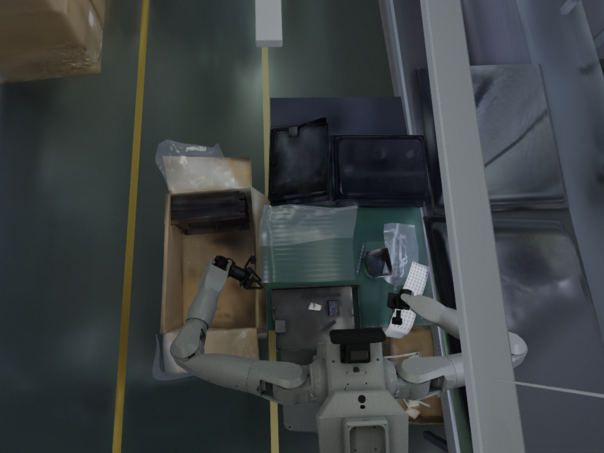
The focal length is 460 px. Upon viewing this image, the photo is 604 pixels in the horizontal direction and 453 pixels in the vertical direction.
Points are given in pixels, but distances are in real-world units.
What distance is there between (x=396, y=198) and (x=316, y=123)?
1.872 feet

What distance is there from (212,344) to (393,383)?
1053 millimetres

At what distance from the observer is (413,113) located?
8.292 ft

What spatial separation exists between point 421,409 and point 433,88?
2.046 meters

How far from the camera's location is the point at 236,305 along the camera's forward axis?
261.5 cm

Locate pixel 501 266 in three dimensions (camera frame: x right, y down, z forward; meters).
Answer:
(0.946, 0.190, 2.180)

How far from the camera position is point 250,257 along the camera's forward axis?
2.065 meters

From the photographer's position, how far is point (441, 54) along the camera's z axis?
93.3 centimetres

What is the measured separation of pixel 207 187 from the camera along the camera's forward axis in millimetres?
2454

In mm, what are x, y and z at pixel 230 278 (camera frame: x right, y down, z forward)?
(-414, 299, 2659)

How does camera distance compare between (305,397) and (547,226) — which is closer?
(305,397)

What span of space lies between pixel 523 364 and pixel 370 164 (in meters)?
1.157

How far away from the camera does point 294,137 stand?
7.831 feet

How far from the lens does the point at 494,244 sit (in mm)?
837

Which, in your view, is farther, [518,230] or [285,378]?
[518,230]

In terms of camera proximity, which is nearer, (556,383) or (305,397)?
(305,397)

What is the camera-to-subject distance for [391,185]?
7.342 feet
